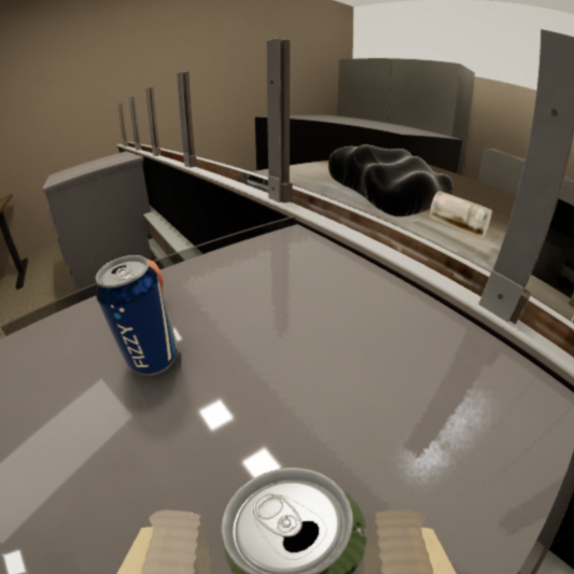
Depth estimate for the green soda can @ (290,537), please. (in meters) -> 0.093
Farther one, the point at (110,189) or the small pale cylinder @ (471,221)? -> point at (110,189)
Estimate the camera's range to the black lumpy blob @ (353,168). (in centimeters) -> 76.8
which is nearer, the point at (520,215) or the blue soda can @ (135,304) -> blue soda can @ (135,304)
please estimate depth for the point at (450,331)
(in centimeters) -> 37.0
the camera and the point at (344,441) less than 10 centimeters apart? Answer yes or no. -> no
